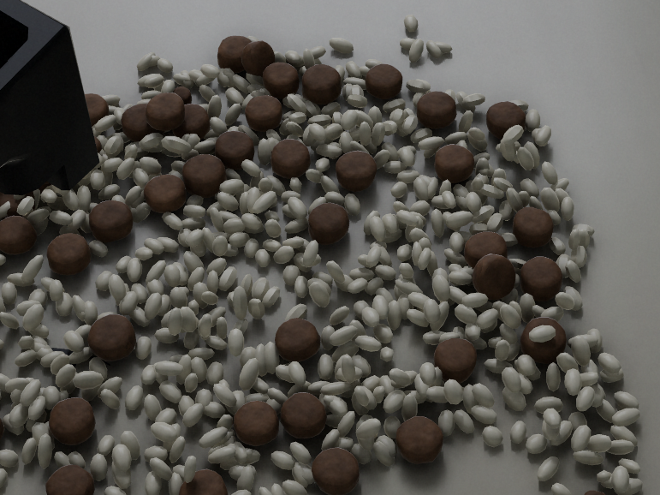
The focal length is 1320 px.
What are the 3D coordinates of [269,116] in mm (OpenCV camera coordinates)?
(-12, -25, 251)

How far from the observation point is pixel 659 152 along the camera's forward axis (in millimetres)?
247

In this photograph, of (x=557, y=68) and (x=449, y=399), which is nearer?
(x=449, y=399)

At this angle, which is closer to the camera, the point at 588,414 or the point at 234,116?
the point at 588,414

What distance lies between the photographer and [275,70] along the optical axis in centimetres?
25.7

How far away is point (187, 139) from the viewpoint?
0.815ft

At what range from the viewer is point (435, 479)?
0.21 meters

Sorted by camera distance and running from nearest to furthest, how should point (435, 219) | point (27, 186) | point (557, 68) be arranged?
point (27, 186), point (435, 219), point (557, 68)

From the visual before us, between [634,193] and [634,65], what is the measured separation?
33mm

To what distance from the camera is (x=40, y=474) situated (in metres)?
0.21

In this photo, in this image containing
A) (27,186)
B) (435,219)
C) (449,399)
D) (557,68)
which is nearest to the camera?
(27,186)

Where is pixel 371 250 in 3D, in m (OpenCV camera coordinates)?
(0.007, 0.001, 0.229)

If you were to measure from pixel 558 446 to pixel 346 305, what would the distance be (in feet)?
0.14

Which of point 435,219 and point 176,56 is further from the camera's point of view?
point 176,56

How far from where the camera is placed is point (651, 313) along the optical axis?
22.6cm

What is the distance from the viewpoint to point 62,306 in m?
0.23

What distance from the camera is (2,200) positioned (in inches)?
9.47

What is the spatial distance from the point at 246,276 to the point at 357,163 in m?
0.03

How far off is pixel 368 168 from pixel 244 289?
0.109ft

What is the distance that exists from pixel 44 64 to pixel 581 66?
16.4 centimetres

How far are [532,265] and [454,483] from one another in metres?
0.04

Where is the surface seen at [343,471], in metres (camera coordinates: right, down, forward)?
(0.002, 0.035, 0.206)

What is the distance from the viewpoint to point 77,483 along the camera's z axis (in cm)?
20.6
